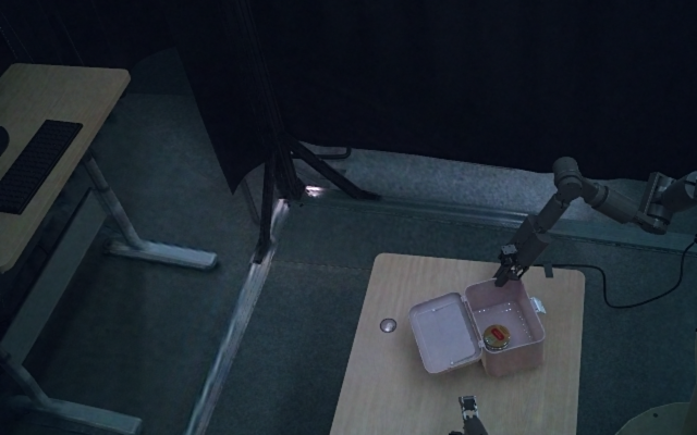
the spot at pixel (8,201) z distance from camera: 2.29 metres
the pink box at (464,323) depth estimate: 2.13 metres
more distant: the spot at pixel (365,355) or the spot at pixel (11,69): The spot at pixel (11,69)
